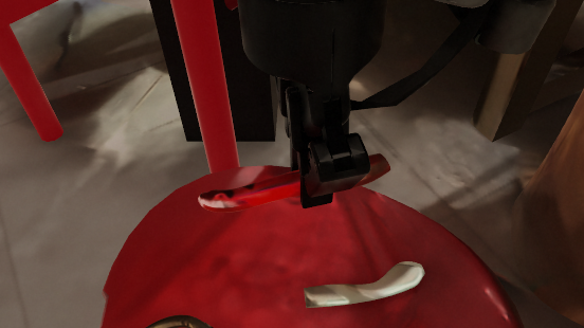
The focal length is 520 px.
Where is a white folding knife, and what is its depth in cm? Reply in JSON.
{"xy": [409, 277], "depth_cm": 41.7}
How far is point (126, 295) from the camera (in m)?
0.431
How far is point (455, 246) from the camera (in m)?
0.440
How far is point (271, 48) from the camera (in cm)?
25.0
